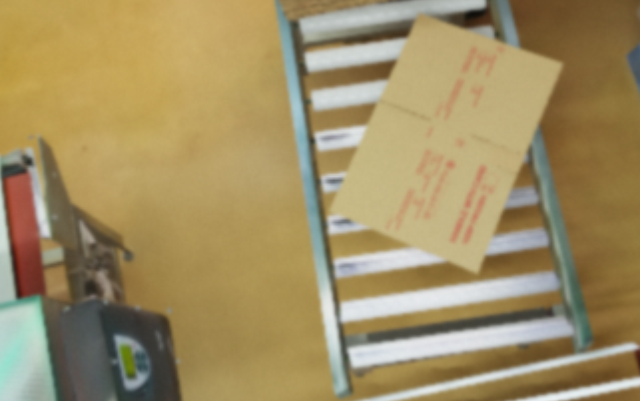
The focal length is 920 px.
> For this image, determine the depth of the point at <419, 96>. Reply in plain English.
The depth at the point at <419, 96> is 2.16 metres.
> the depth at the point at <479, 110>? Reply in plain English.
The point at <479, 110> has a depth from the camera of 2.13 metres.
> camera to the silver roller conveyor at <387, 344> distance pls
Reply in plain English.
Along the camera's viewing axis, the silver roller conveyor at <387, 344> is 2.04 metres out.
